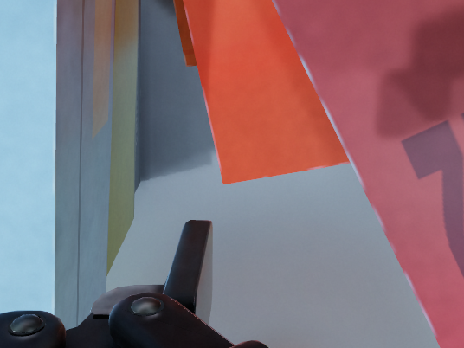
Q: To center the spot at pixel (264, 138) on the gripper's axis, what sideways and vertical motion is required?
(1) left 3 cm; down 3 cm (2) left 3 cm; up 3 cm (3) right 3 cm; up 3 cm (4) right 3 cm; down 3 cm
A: 1
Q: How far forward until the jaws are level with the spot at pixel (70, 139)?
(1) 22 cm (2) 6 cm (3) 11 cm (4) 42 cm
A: 3
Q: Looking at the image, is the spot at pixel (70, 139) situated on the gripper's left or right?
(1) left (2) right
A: 1
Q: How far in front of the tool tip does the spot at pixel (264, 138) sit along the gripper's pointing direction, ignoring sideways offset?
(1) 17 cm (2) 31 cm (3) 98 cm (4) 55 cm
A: 1
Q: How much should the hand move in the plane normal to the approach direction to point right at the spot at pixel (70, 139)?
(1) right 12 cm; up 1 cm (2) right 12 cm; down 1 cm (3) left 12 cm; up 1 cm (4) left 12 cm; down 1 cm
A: 4
